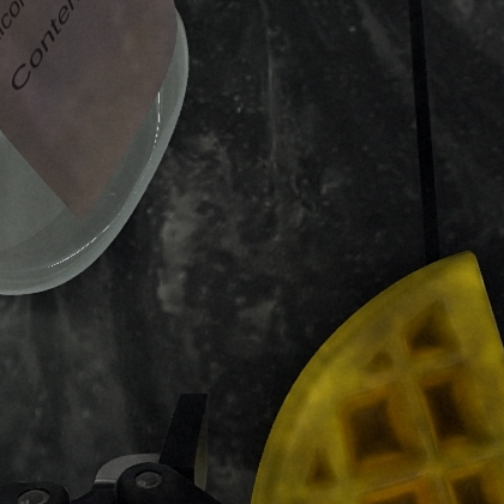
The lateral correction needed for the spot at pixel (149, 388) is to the left.
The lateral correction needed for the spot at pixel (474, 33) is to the right.
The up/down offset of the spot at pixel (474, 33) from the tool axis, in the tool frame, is 106 millimeters up.
